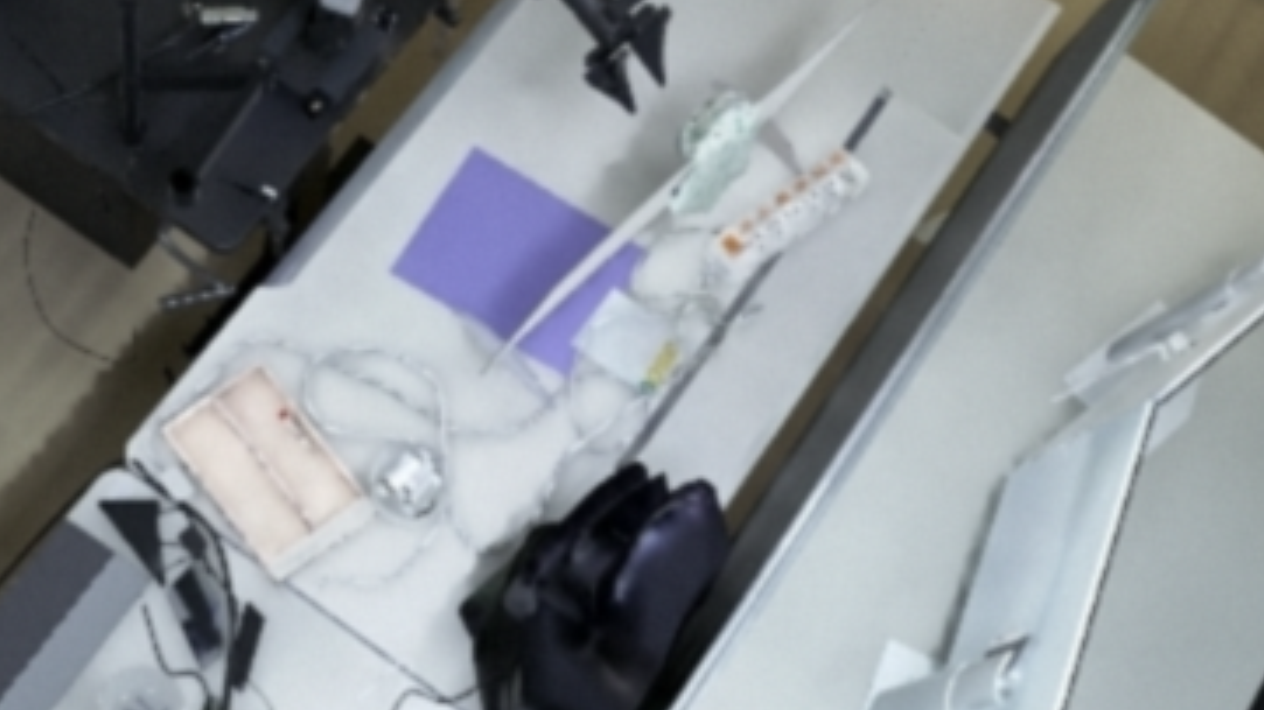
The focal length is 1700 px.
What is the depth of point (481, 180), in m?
2.640
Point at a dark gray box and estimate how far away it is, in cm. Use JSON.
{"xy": [8, 701], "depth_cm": 226.7}
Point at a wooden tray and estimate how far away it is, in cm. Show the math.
Position in the image: (281, 494)
Edge pixels: (209, 395), (328, 550)
Size in the image = sqrt((328 - 209)^2 + (550 - 395)^2) = 195 px
Physical size ≈ 28.8 cm
Depth = focal length * physical size / size in the image = 1700 * 28.8 / 195 = 251.1 cm
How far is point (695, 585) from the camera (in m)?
2.068
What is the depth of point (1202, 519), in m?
2.705
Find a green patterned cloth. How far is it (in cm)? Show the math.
Position in the image: (723, 159)
Edge pixels: (695, 213), (729, 91)
Size in the image = sqrt((729 - 695)^2 + (213 - 91)^2) = 127 px
Physical size ≈ 17.5 cm
Depth = focal length * physical size / size in the image = 1700 * 17.5 / 127 = 234.3 cm
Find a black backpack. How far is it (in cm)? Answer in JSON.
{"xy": [656, 547], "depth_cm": 204.7}
